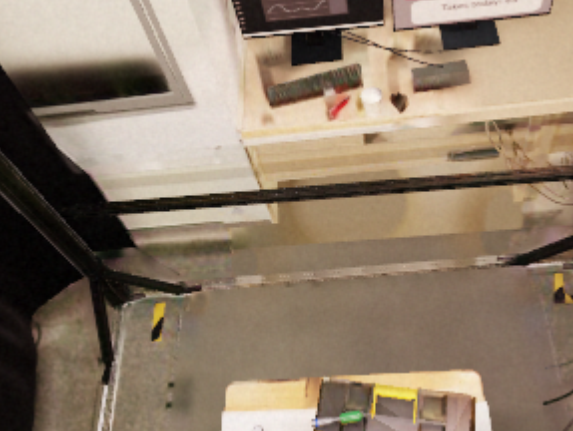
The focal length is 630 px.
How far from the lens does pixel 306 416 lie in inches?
77.21

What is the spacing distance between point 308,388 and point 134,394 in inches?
40.63

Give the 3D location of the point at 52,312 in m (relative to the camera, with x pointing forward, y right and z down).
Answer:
(3.013, -1.079, 0.444)

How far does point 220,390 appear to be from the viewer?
268.6 centimetres

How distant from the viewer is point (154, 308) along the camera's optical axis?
293.2 centimetres

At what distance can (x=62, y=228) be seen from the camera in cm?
236.8

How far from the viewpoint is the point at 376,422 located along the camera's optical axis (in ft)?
5.283

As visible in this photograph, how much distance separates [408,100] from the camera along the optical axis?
2.318m

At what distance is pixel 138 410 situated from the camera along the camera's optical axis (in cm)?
270.5

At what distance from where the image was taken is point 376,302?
108.73 inches

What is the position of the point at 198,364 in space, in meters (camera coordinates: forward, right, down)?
(2.761, -0.371, 0.633)
